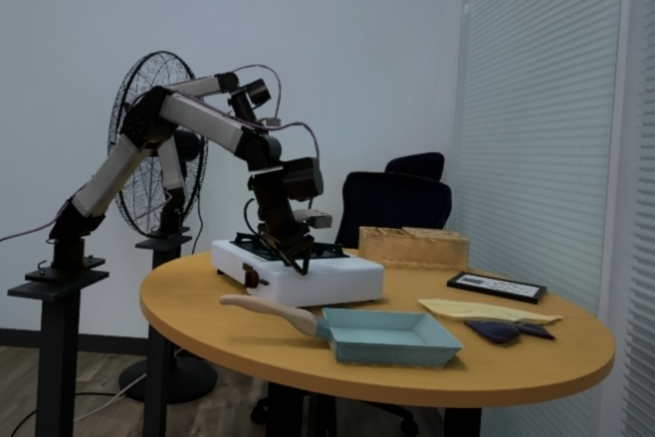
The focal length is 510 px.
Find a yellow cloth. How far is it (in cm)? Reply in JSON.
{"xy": [465, 314], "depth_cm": 101.3}
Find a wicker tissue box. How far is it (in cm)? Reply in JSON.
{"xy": [417, 249], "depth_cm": 148.1}
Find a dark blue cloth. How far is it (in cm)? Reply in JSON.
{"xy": [505, 335], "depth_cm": 91.0}
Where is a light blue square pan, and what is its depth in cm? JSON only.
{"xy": [342, 336], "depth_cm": 88.0}
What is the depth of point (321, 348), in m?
0.827
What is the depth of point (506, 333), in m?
0.919
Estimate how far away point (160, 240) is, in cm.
163.3
